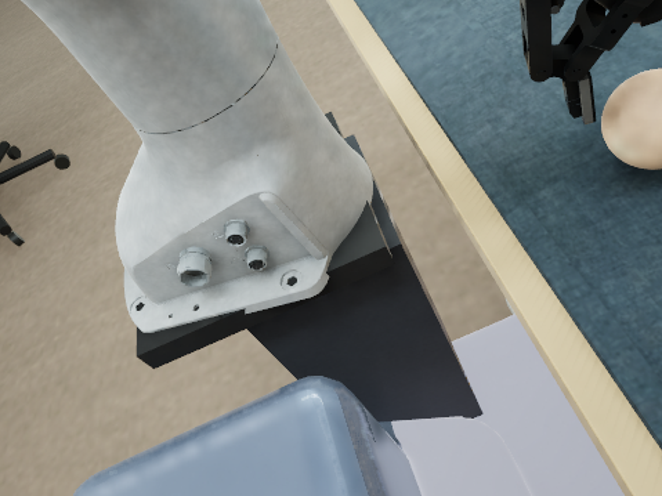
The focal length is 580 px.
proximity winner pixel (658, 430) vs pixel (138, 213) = pixel (658, 430)
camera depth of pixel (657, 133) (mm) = 341
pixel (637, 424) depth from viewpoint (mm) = 307
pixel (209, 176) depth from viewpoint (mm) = 360
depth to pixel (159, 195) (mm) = 379
